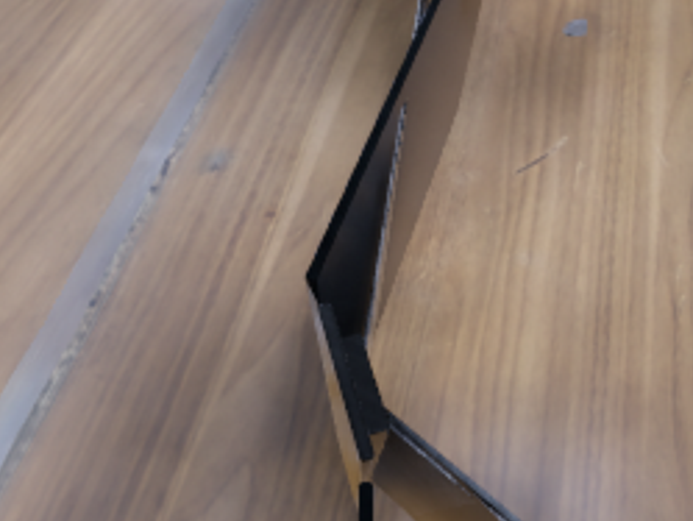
How far is the point at x=293, y=480 from me, looking through this camera? (in inches) Use a full sentence.
Answer: The point at x=293, y=480 has a depth from the camera of 8.2 in.
Work out how far the interlocking flat panels located at x=354, y=349 is from the camera's viewpoint. (in inches) Use a full sentence.
Answer: The interlocking flat panels located at x=354, y=349 have a depth from the camera of 3.7 in.
Work out how far the point at x=649, y=29 is from the camera's viewpoint. (in inches) Use a full sentence.
Answer: The estimated depth of the point at x=649, y=29 from the camera is 12.4 in.
Taking 4 in as the threshold, is the point at x=151, y=313 beyond it from the camera? (yes/no)
Answer: yes
depth from camera for the point at x=571, y=305
(in inches) Use a full sentence.
Answer: From where the picture was taken, the point at x=571, y=305 is about 9.2 in away.
the point at x=290, y=146 or the point at x=224, y=293 nearer to camera
Use a full sentence.
Answer: From the camera's viewpoint, the closer of the point at x=290, y=146 and the point at x=224, y=293 is the point at x=224, y=293.
